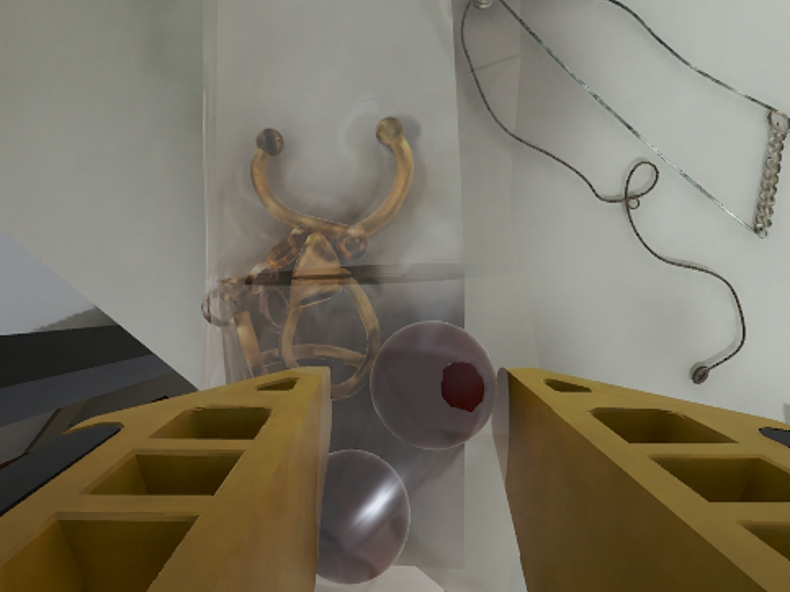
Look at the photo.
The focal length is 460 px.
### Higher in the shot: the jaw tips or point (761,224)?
point (761,224)

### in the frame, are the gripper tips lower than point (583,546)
no

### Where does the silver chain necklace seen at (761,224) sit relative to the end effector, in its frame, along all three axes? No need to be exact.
right 12 centimetres, up 0 centimetres and forward 7 centimetres

